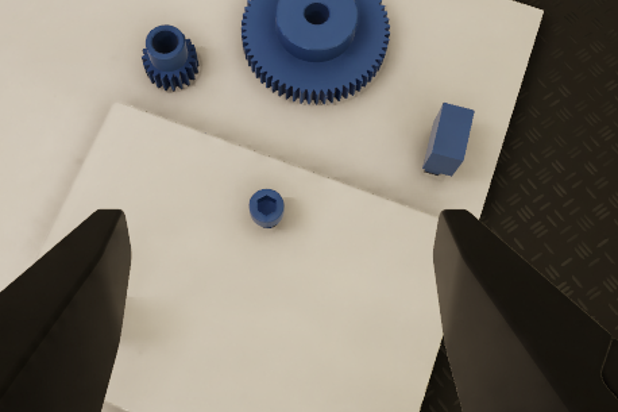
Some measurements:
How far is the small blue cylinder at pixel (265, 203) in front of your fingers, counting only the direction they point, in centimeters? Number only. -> 11.3
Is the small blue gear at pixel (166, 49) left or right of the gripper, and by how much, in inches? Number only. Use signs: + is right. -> -1.9
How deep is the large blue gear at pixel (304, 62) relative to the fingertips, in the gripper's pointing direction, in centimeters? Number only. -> 17.2
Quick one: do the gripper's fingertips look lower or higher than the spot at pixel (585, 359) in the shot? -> higher
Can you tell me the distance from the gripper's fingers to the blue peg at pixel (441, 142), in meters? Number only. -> 0.155
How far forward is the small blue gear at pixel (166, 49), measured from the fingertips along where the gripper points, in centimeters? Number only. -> 18.0
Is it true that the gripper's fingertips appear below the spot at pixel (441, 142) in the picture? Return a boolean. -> true
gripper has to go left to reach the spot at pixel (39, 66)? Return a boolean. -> true
